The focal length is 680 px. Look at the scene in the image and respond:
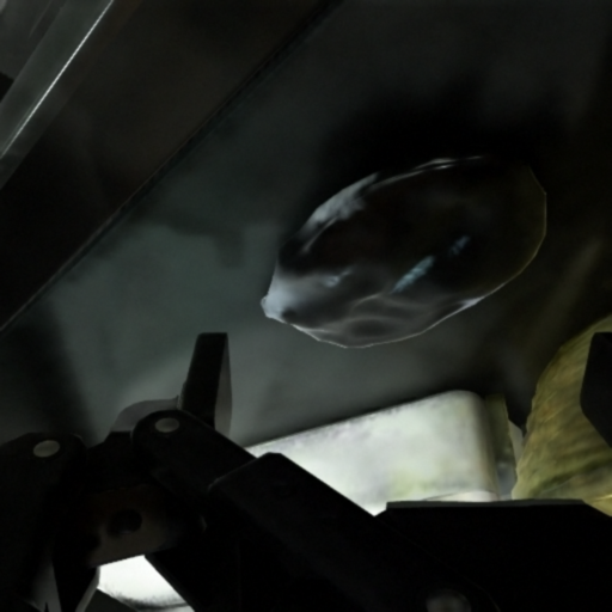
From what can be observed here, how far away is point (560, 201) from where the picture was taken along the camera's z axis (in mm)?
169

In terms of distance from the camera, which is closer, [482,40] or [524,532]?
[524,532]

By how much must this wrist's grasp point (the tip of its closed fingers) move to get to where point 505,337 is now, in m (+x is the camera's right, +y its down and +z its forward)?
(0.042, 0.001, 0.053)

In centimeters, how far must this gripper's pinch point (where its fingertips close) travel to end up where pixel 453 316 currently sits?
4.7

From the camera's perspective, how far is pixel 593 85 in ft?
0.457

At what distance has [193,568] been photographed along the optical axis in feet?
0.375

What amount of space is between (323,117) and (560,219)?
2.78 inches

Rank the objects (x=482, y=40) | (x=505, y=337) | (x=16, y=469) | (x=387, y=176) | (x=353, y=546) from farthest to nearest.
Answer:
1. (x=505, y=337)
2. (x=387, y=176)
3. (x=482, y=40)
4. (x=16, y=469)
5. (x=353, y=546)

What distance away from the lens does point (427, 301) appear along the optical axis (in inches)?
7.29

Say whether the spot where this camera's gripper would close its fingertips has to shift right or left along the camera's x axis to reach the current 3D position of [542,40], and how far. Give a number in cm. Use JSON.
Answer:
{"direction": "right", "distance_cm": 2.1}

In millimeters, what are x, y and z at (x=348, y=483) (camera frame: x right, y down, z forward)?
(16, 69, 263)

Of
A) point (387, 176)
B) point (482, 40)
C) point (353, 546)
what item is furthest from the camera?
point (387, 176)

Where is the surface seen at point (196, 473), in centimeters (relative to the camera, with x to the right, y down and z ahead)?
(-1.6, 2.5, 10.1)

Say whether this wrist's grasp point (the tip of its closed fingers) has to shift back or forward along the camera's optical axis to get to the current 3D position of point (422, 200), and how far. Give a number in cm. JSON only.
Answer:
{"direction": "back", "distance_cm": 2.0}

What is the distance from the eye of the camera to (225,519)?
0.308 feet

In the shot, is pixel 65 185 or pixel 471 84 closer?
pixel 471 84

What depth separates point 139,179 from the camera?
164mm

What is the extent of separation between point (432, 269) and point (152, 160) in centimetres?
7.4

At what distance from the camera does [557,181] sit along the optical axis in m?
0.163

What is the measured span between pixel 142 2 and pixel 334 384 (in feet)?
0.529

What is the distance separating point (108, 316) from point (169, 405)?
9.3 cm

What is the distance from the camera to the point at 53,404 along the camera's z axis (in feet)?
0.883

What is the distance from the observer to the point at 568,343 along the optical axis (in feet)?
0.736

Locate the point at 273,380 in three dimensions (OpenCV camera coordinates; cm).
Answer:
(-1.2, 2.8, 25.3)

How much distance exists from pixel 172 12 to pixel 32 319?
0.123 meters

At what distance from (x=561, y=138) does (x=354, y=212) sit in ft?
0.159

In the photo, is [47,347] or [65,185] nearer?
[65,185]
